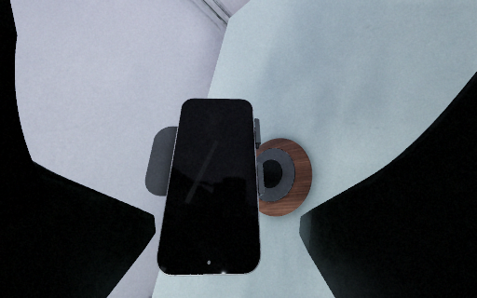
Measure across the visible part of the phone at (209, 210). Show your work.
Physical size ≈ 14.5 cm
Edges: (209, 98), (209, 275)
Size in pixels = 275 - 98 = 177 px
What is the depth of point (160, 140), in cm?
15.8
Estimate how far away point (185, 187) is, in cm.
13.2
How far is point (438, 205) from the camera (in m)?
0.032
